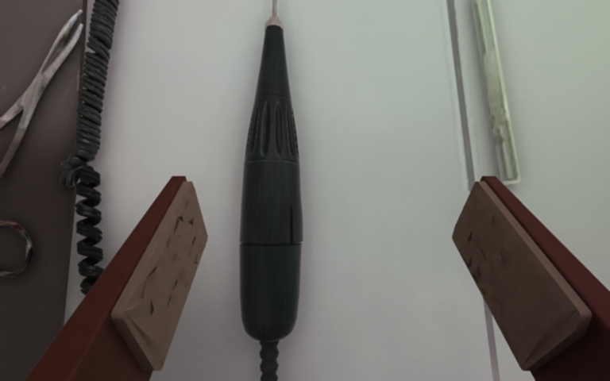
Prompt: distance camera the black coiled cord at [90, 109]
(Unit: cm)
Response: 14.9

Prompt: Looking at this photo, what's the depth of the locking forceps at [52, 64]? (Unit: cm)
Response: 15.3

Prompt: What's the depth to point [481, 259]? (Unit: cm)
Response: 7.7

